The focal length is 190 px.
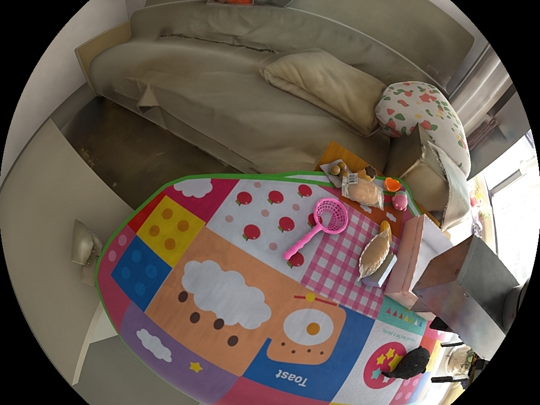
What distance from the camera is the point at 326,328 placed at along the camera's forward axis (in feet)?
0.875

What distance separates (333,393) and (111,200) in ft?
2.150

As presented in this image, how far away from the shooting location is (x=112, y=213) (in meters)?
0.343

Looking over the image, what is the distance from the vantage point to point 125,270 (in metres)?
0.262

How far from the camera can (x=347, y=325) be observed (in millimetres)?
273

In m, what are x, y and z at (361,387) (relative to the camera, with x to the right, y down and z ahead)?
(0.185, 0.373, 0.210)

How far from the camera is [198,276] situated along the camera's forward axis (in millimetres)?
275

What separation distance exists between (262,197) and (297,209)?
2.74 inches

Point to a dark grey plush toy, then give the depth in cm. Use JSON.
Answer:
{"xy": [408, 360], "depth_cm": 21.2}

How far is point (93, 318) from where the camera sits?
0.231 m

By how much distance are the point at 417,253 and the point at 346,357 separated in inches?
9.57

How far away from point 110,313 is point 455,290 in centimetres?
49.9

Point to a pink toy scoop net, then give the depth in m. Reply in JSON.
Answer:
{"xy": [286, 256], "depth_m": 0.286}

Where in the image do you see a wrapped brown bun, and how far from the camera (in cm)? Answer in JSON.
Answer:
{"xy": [371, 251], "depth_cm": 29.7}

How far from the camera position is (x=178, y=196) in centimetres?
34.0

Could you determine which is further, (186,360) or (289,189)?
(289,189)

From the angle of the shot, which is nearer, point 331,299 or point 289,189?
point 331,299

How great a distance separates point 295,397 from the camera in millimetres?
199

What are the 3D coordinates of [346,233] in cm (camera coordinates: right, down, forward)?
(15.2, 6.2, 34.5)

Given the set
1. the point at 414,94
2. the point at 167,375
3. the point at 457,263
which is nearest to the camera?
the point at 457,263

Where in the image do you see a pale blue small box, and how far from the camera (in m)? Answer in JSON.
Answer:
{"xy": [377, 275], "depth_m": 0.285}

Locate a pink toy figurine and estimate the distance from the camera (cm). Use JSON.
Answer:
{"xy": [398, 203], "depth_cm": 36.4}
